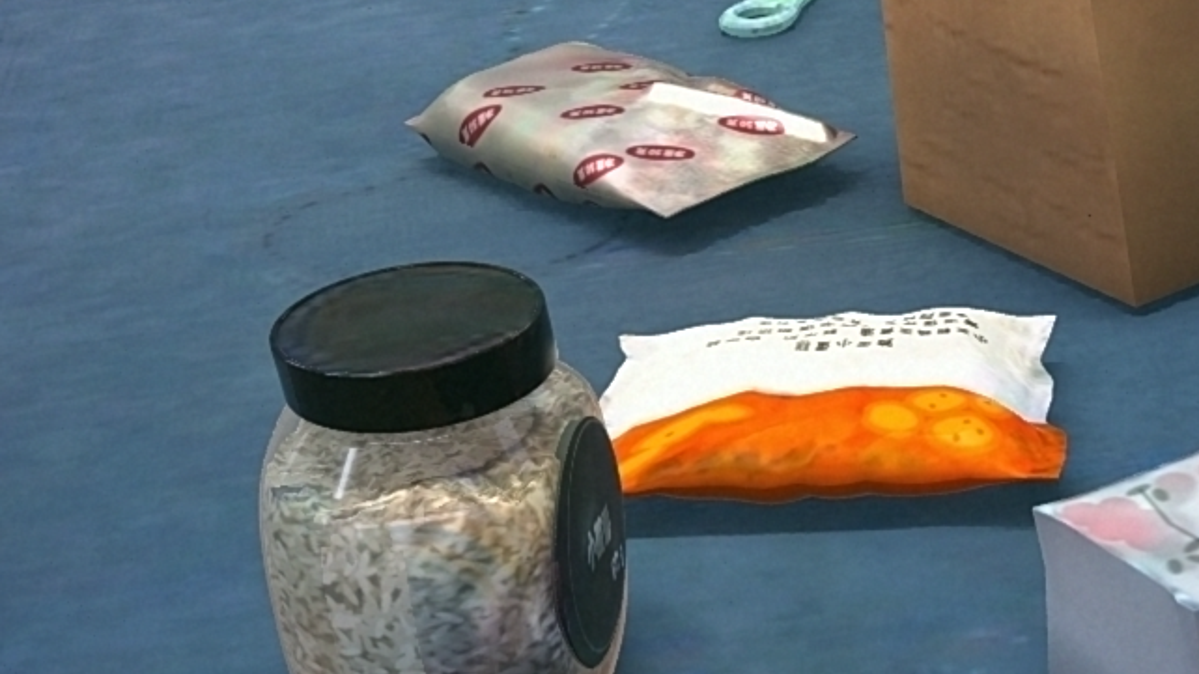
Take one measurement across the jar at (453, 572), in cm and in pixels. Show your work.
Real span: about 8.8 cm
Endpoints: (271, 602), (625, 544)
Span in the image = sqrt((625 - 271)^2 + (602 - 544)^2) = 359 px
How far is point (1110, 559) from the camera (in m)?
0.649
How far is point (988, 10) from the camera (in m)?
0.875
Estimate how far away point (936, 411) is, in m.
0.771
